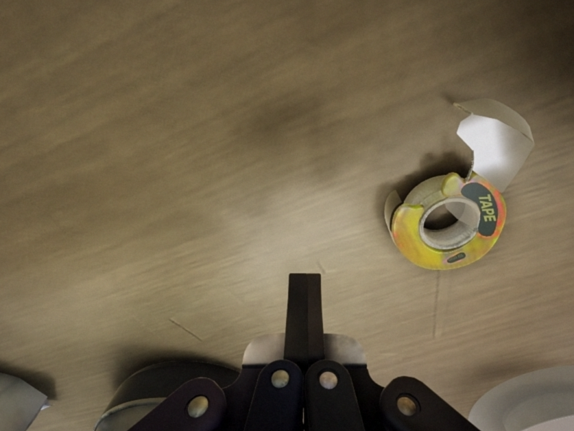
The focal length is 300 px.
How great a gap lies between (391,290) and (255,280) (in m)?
0.084

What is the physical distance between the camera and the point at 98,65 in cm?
13.4

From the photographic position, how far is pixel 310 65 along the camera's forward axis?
4.92 inches

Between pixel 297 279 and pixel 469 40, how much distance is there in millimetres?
116

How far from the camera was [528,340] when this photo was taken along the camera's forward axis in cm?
19.7

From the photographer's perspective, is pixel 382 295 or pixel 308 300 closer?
pixel 308 300

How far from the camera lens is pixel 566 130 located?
12.7 cm

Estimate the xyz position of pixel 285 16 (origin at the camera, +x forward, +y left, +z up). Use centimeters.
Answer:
(11.7, 0.0, 7.8)

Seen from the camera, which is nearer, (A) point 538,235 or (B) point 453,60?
(B) point 453,60

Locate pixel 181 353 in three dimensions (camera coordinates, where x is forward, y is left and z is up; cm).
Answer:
(23.4, 7.6, -10.1)

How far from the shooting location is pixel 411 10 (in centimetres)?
11.1

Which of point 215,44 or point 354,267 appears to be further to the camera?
point 354,267

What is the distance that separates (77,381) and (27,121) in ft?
0.707

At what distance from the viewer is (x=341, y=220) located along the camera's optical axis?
0.163 meters

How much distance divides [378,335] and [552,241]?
11.8 centimetres

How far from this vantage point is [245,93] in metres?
0.134

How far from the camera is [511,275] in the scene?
0.171 m
